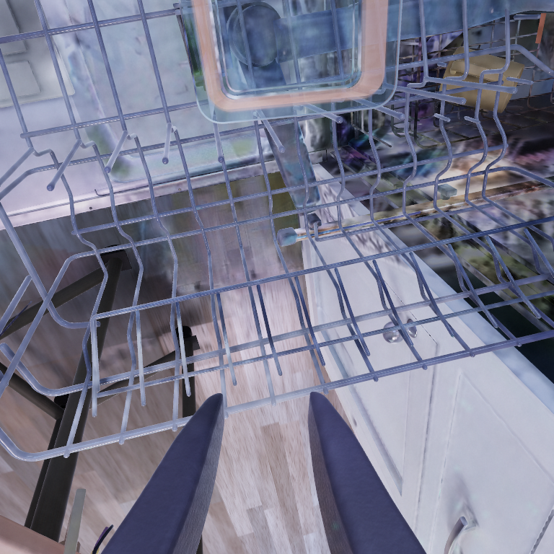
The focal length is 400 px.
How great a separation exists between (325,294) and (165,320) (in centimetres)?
48.0

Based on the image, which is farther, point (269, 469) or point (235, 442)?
point (269, 469)

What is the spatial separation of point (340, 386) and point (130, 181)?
21.25 inches

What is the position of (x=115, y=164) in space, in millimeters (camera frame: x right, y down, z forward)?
(-264, -183, 646)

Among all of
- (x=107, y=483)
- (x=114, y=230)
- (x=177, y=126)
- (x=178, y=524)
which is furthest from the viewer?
(x=107, y=483)

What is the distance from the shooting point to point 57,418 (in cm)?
109.2

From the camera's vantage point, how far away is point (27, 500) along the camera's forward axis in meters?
1.42

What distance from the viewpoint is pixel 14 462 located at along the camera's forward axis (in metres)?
1.30

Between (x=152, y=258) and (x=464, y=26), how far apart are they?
880mm

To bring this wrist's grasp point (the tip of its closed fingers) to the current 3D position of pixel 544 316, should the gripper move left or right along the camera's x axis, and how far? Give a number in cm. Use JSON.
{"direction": "right", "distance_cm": 18.7}

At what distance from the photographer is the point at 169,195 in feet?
3.13

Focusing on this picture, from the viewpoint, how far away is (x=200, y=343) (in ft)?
3.96

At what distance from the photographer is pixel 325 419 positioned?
0.370 ft

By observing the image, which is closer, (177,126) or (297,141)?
(297,141)

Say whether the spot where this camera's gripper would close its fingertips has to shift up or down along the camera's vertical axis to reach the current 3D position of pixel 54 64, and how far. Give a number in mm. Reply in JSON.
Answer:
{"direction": "up", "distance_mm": 185}

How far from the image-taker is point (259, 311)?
119.2cm

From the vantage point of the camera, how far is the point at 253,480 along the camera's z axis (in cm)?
164.8

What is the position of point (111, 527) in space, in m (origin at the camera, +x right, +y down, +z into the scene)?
(-0.150, 0.227, 0.358)

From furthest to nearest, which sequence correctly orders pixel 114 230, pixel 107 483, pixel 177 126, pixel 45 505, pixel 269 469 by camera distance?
pixel 269 469 > pixel 107 483 > pixel 114 230 > pixel 177 126 > pixel 45 505

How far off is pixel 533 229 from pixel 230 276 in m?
0.85

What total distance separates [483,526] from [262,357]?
34.5cm

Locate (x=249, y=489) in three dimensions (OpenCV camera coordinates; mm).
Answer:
(-114, 898, 1676)

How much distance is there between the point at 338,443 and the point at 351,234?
283mm

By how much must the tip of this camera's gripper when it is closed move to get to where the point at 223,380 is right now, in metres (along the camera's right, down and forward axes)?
(-0.033, 0.023, 0.136)

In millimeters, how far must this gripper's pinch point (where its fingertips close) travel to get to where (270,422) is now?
1434

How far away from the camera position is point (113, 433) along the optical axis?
1331 millimetres

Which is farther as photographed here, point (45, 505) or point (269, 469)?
point (269, 469)
